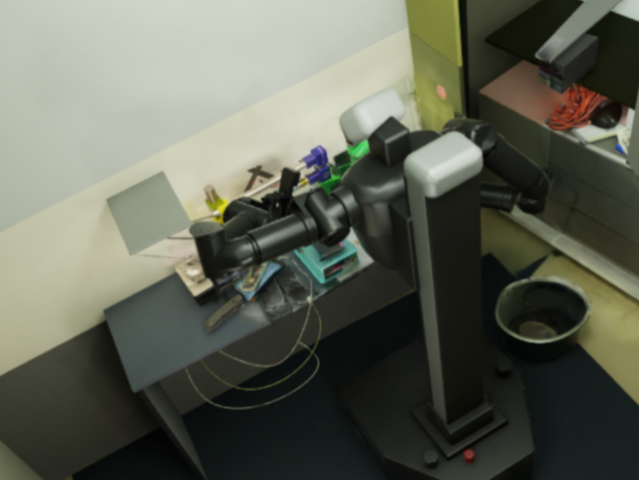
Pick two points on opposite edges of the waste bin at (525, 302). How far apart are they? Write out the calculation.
True span ≈ 36.0 cm
Edges: (519, 358), (559, 276)
Span in the image = √((559 - 519)² + (358 - 276)²) = 91 px
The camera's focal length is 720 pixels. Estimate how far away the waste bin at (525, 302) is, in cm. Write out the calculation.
Distance = focal length × true span / span in the image = 720 × 36.0 / 91 = 284.8 cm
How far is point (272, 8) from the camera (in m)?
2.077
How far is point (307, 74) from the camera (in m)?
2.273
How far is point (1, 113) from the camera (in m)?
1.944
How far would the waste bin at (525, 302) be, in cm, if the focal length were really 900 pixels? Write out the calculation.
Distance = focal length × true span / span in the image = 900 × 36.0 / 91 = 356.0 cm
